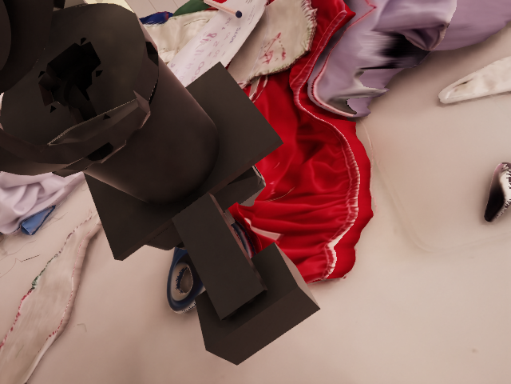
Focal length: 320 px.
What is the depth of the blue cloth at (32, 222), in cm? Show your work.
Physical size ≈ 5.5 cm
Edges: (22, 233), (49, 206)
Size in pixels = √((49 - 22)² + (233 - 206)²) = 38 px
Distance from the camera = focal length × physical size / size in pixels = 320 × 5.5 / 38 = 46.3 cm
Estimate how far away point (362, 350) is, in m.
0.205
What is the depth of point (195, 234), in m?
0.133
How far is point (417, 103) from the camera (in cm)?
28.6
